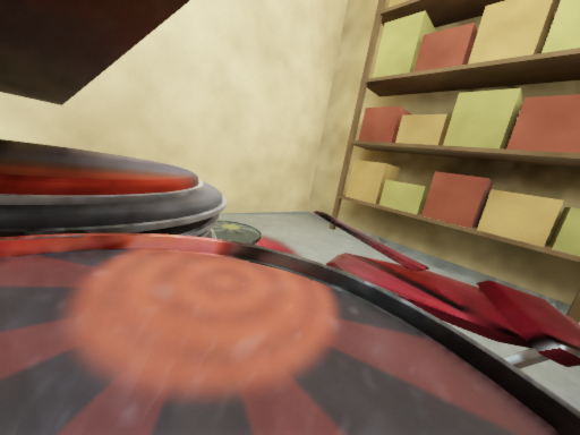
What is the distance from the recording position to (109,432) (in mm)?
45

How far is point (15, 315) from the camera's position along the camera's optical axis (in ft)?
0.213

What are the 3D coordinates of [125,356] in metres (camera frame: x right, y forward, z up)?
(-0.043, 0.060, -0.036)

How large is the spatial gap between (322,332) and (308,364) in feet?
0.051

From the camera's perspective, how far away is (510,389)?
7.4 cm

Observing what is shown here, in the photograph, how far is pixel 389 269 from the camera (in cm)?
63.9

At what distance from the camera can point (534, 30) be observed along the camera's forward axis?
1226 millimetres

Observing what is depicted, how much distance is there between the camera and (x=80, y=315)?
2.73 inches

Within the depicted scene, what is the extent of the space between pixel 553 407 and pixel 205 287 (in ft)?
0.383

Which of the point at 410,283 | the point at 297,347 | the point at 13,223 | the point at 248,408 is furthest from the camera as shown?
the point at 410,283

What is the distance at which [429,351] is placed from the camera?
8.5 centimetres

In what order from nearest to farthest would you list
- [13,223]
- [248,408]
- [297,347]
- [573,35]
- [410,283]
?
[248,408] → [297,347] → [13,223] → [410,283] → [573,35]

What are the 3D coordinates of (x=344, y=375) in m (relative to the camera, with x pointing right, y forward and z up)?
(0.016, 0.068, -0.047)

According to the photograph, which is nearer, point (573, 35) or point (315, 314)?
point (315, 314)

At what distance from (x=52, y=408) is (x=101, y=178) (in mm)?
117

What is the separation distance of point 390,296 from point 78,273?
0.127 m

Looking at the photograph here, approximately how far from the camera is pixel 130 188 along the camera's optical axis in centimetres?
13.8

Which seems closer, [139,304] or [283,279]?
[139,304]

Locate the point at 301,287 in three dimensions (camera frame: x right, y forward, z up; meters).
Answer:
(0.006, 0.110, -0.033)

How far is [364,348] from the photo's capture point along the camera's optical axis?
8.0cm

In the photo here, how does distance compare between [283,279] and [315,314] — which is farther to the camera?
[283,279]

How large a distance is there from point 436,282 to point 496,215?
115.7 centimetres

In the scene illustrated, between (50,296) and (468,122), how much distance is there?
6.251 ft
